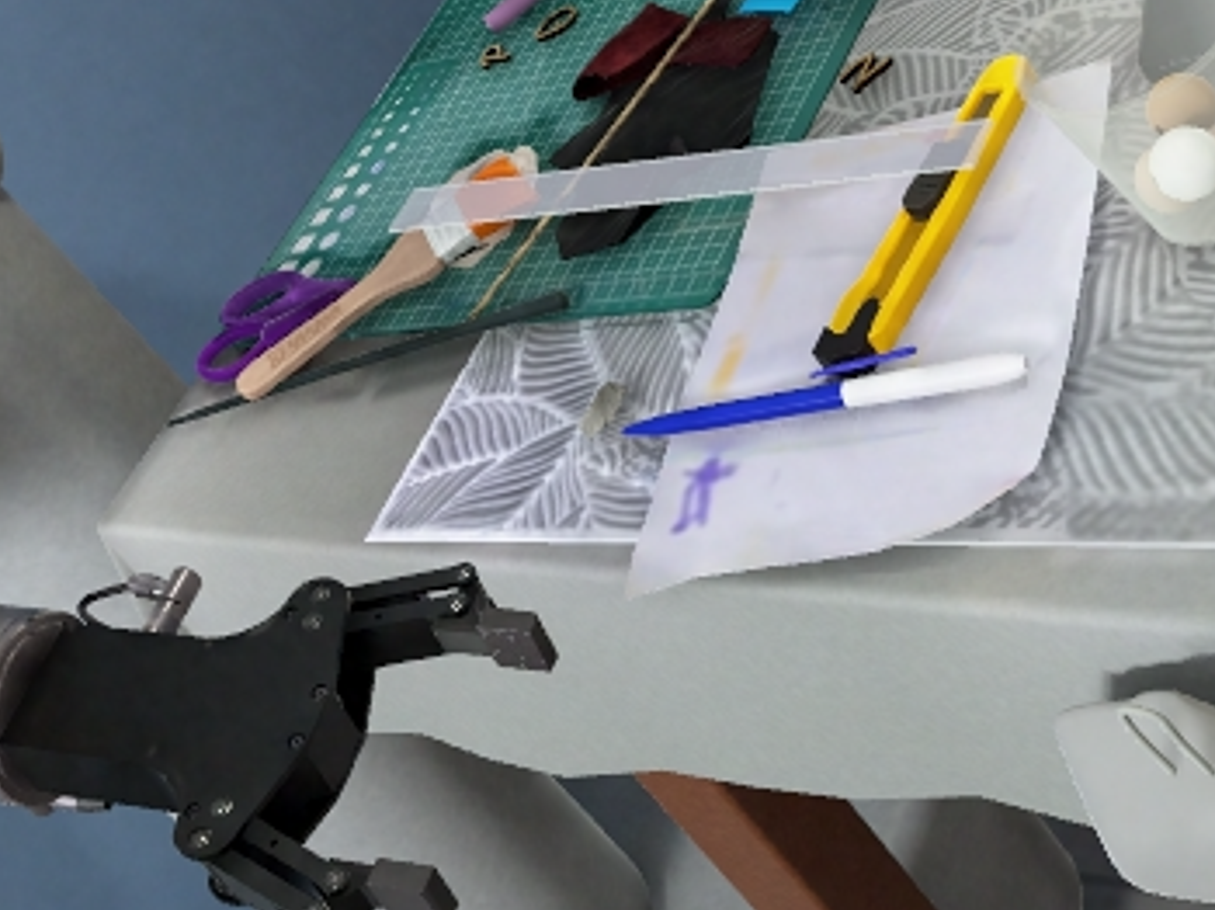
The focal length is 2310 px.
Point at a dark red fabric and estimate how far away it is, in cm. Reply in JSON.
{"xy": [630, 60], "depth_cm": 102.4}
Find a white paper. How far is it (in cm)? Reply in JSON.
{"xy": [987, 286], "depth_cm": 79.7}
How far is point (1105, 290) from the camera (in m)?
0.769
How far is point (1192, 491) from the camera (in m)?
0.682
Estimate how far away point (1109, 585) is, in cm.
67.5
